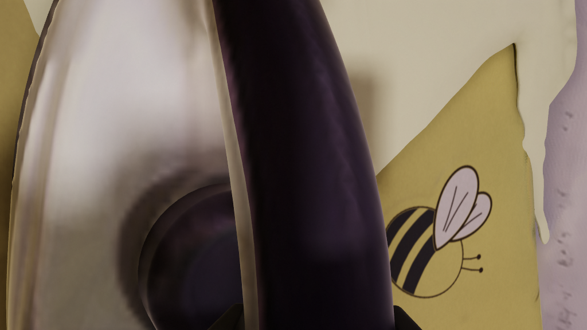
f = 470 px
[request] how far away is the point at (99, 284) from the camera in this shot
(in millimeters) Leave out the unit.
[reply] 135
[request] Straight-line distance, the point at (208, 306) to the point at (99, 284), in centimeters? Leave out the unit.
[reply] 3.2
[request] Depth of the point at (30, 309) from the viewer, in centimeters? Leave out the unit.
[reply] 13.5
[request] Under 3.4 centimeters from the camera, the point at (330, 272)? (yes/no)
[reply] No
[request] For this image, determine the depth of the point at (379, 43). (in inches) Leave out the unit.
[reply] 9.9
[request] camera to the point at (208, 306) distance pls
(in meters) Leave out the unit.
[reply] 0.131
